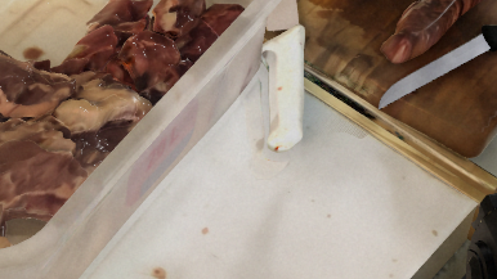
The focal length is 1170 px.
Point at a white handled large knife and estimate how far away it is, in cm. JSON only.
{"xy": [285, 134], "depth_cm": 111.1}
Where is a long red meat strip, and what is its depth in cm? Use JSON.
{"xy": [407, 39], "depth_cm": 118.2}
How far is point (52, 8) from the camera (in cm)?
123.9
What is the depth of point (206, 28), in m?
1.158
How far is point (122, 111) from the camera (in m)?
1.095
